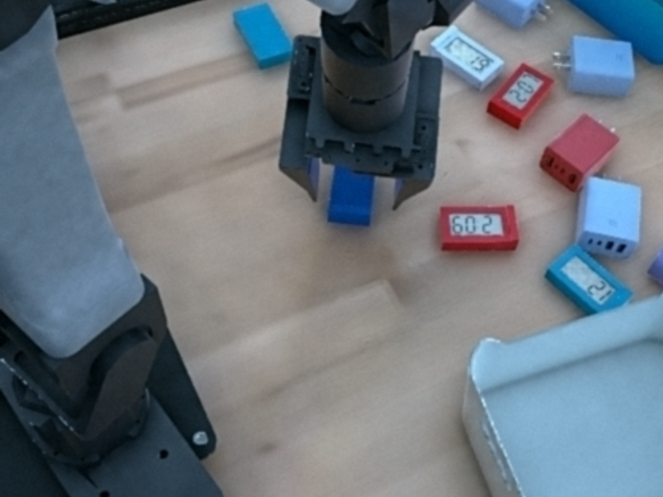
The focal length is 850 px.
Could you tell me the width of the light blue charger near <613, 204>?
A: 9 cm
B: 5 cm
B
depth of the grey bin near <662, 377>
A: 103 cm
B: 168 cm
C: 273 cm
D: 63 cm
D
